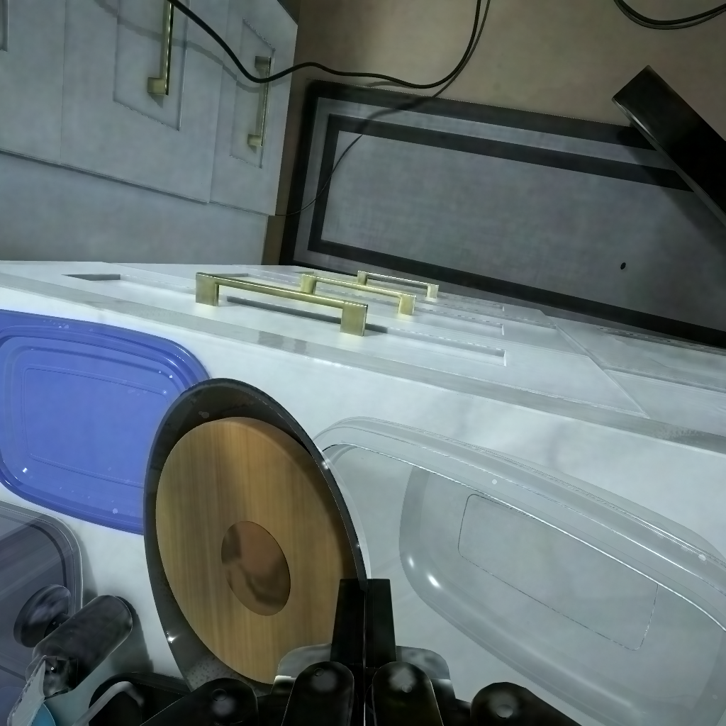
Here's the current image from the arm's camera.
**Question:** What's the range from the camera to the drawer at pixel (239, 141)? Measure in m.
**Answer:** ~0.892 meters

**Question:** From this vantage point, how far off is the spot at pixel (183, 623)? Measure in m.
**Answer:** ~0.211 meters

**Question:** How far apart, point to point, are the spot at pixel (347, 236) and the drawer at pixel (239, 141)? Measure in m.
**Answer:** ~0.353 meters

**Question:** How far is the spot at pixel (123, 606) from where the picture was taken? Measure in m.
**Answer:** ~0.294 meters

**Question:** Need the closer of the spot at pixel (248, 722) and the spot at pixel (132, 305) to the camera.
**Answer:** The spot at pixel (248, 722)

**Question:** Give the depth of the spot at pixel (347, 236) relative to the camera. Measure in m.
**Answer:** ~1.174 meters

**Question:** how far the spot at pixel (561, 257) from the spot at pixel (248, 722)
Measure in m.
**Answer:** ~1.108 meters

